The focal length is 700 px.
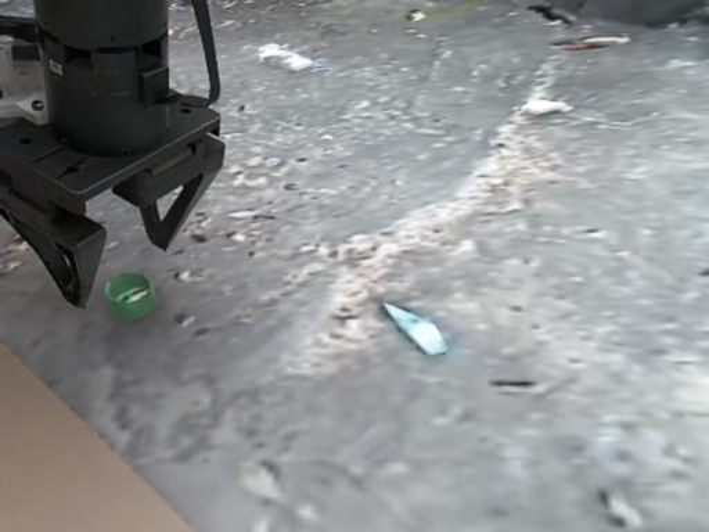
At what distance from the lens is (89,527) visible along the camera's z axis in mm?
283

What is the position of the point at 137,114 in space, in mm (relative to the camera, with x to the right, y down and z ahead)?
(-101, -70, 327)

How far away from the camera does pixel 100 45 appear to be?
0.30m

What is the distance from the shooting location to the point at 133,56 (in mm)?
308

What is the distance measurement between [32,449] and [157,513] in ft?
0.24

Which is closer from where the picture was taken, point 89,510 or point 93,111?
point 89,510

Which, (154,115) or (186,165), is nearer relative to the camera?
(154,115)

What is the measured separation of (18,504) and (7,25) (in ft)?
0.79

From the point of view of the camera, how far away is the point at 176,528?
28.1 centimetres

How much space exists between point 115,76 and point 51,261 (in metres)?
0.12

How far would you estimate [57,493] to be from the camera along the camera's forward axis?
0.30 meters

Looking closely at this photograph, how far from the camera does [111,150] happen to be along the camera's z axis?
33.3 centimetres

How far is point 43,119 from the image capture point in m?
0.34

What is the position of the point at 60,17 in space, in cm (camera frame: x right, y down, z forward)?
(-12.1, -10.3, 29.1)

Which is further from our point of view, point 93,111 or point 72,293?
point 72,293

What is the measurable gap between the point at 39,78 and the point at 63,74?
0.07m

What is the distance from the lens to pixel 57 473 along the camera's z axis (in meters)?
0.30
